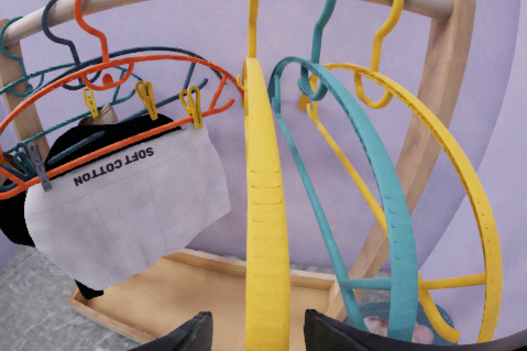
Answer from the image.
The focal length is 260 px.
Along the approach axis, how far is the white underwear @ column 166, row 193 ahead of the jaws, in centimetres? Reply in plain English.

Roughly 23 centimetres.

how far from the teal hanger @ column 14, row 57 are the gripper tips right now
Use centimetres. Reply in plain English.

Close to 40 centimetres.

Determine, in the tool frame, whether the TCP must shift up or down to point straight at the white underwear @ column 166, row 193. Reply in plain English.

Move the gripper down.

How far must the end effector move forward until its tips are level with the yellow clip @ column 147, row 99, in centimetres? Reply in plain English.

Still 25 centimetres.

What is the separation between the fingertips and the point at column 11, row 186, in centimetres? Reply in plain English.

Estimated at 32 centimetres.

